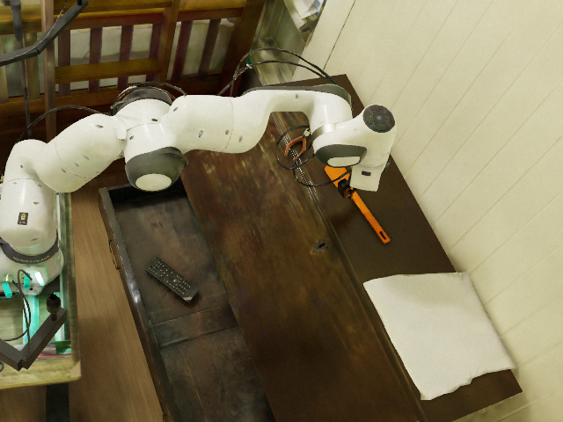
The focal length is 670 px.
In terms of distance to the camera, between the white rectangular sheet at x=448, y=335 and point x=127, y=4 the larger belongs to point x=127, y=4.
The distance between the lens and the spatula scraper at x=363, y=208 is 1.8 meters.
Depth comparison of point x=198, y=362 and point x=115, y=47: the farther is point x=115, y=47.
